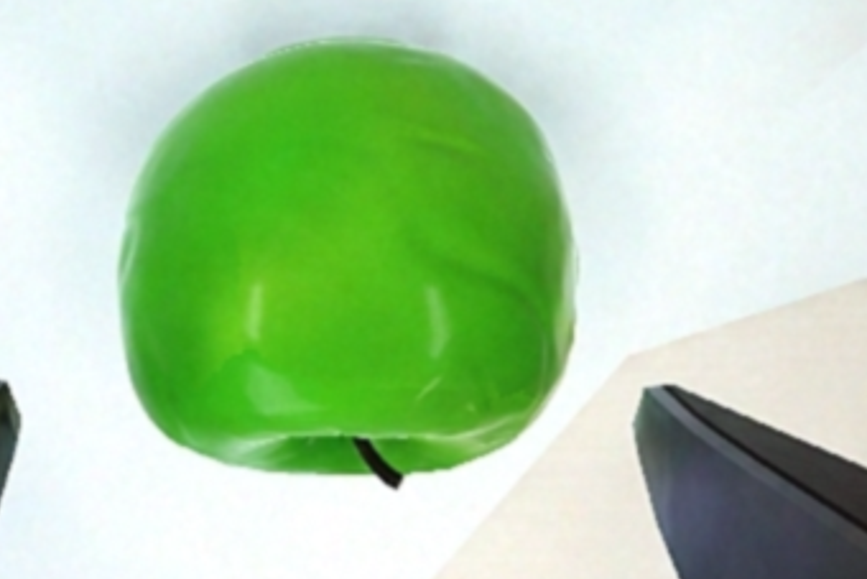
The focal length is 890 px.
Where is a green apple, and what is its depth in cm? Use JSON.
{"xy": [432, 241], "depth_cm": 11.9}
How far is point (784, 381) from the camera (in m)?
0.235
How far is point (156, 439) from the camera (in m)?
0.250
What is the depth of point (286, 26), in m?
0.175
